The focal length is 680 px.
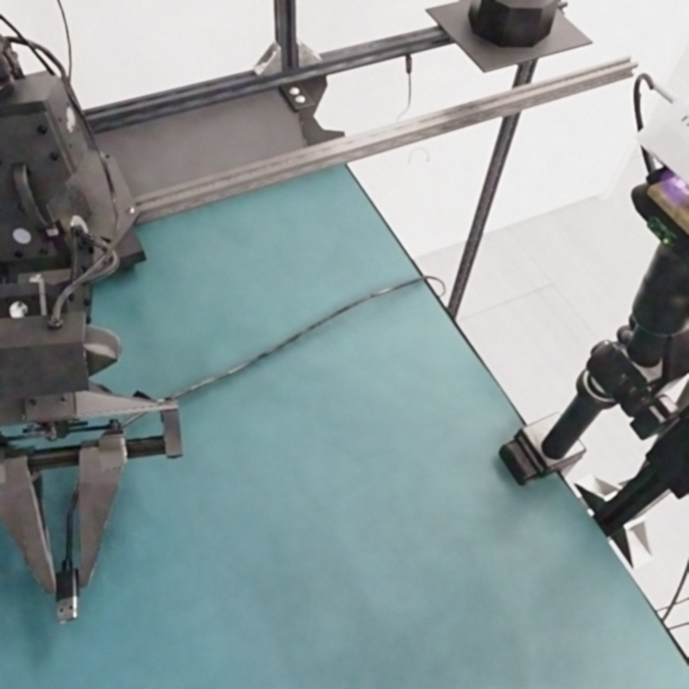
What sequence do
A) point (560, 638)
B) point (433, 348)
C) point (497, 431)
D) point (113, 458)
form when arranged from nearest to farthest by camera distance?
point (113, 458)
point (560, 638)
point (497, 431)
point (433, 348)

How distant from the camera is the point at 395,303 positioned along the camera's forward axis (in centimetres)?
61.8

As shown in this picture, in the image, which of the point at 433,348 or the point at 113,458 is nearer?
the point at 113,458

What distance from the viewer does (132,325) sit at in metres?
0.591

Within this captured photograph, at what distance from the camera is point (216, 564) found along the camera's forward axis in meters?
0.481

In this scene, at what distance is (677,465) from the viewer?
1.326ft

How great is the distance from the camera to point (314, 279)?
629 mm

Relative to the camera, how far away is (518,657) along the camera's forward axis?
45.7cm

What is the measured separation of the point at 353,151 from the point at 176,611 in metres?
0.472

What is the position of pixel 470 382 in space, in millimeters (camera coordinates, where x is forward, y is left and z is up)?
(573, -106, -32)

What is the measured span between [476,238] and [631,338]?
88.2 centimetres

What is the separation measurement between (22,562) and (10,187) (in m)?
0.259

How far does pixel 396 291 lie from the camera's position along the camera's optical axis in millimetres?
626

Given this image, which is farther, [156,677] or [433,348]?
[433,348]

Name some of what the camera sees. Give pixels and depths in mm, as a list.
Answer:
- thin dark cable (406, 283): 613 mm
- black usb plug (69, 593): 425 mm

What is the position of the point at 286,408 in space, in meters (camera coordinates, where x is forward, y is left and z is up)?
(0.553, 0.047, -0.052)

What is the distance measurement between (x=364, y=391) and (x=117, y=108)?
0.424 m

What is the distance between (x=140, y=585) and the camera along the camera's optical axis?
47.1 cm
